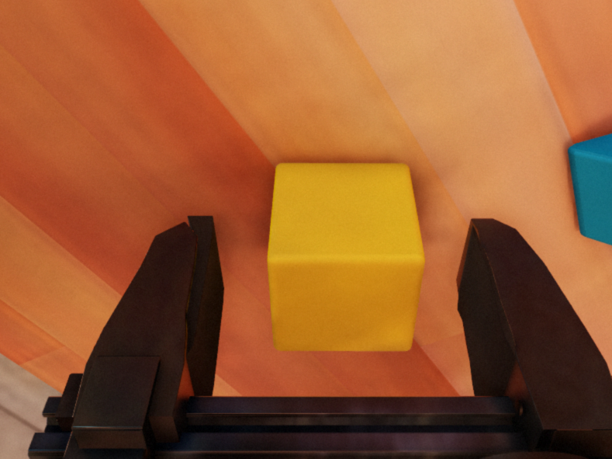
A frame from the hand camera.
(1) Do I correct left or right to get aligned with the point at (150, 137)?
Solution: left
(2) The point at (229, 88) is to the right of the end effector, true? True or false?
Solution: False.
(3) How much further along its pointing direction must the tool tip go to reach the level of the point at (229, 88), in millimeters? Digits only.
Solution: 12
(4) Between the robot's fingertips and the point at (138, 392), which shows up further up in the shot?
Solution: The robot's fingertips.
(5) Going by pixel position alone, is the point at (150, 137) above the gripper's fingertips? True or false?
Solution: True.
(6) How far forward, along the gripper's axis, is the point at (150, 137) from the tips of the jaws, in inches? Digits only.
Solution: 0.5
